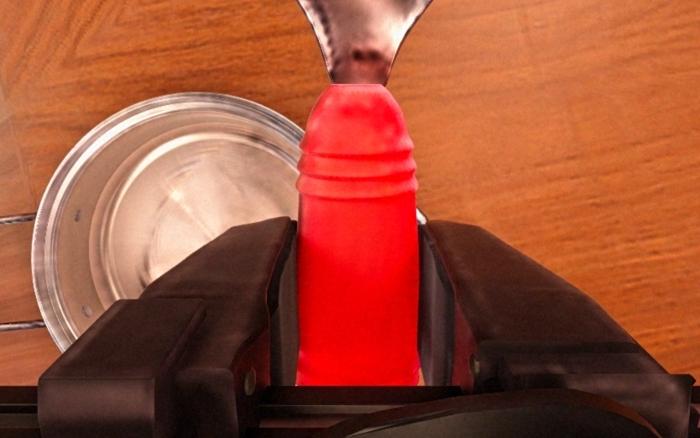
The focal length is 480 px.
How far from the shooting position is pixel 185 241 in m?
0.174

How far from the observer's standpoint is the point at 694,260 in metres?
0.179

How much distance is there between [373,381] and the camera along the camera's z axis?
0.275ft

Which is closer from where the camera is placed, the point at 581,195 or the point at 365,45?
the point at 365,45

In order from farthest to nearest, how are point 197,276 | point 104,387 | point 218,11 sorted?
point 218,11
point 197,276
point 104,387

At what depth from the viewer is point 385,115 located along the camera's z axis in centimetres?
7.3

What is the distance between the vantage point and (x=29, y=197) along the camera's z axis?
0.572 ft

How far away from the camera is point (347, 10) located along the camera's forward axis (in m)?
0.075

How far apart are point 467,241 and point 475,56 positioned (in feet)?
0.406

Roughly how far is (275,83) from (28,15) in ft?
0.303

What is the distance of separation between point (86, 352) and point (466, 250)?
48 mm

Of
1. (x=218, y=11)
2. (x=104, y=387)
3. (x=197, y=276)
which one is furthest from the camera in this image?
(x=218, y=11)

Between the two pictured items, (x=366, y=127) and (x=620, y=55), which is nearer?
(x=366, y=127)

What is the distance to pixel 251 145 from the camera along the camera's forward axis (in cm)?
17.4

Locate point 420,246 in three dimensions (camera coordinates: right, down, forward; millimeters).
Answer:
(12, 5, 84)

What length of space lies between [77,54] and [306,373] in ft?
0.502

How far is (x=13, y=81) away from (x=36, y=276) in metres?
0.078

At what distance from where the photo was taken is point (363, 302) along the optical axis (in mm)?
79

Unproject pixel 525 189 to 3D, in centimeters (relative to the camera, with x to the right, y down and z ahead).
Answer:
(6.5, -1.1, 17.7)

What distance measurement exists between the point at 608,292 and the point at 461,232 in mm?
131

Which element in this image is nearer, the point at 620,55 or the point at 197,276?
the point at 197,276

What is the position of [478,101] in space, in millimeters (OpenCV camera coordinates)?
(48, -44, 176)

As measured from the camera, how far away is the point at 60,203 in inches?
5.83
